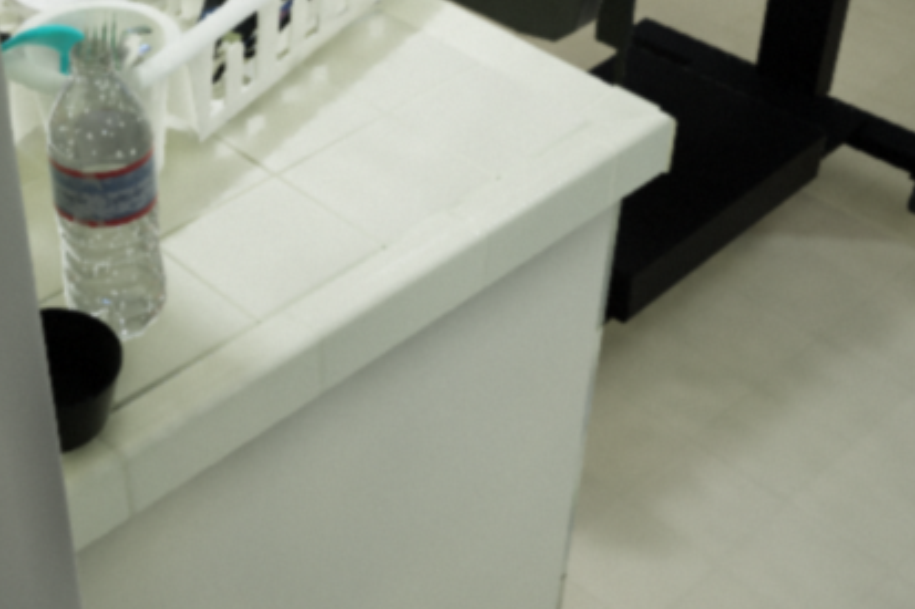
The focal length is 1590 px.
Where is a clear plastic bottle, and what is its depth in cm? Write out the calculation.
Location: (127, 295)
Edges: (51, 194), (159, 183)
Span in the image = √((159 - 51)² + (194 - 183)²) = 109 px
Real span ≈ 6.3 cm
Depth = focal length · real span / span in the image = 1590 · 6.3 / 109 = 91.9 cm
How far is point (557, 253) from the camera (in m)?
1.183
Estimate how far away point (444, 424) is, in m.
1.187
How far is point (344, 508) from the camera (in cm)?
114.4
